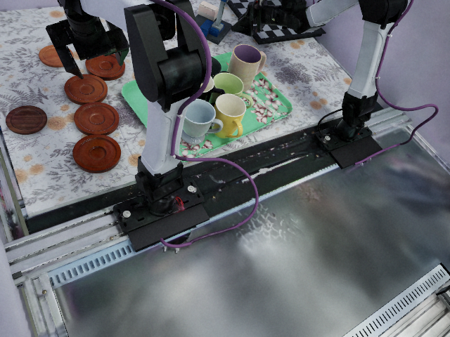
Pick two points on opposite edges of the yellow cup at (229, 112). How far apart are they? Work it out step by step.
Physical span: about 11.6 cm
Edges: (229, 94), (229, 138)
Span in pixels = 138 - 94 = 44 px
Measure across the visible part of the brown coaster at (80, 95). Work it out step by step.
Physical span: about 11.1 cm
Edges: (64, 92), (107, 85)
Span in pixels = sqrt((107 - 64)^2 + (92 - 85)^2) = 44 px
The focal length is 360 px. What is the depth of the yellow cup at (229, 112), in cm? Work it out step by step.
Distance from the camera = focal length * physical span / span in pixels = 360 * 11.6 / 44 = 94.9 cm
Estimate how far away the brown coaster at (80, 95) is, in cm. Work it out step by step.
Distance from the camera = focal length * physical span / span in pixels = 360 * 11.1 / 44 = 90.8 cm
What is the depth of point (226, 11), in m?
1.358
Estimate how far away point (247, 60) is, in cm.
110.1
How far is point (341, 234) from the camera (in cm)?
89.8
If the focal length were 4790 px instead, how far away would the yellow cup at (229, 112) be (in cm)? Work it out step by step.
Distance from the camera = focal length * physical span / span in pixels = 4790 * 11.6 / 44 = 1262.8 cm
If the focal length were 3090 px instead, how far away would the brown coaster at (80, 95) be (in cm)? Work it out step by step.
Distance from the camera = focal length * physical span / span in pixels = 3090 * 11.1 / 44 = 779.5 cm
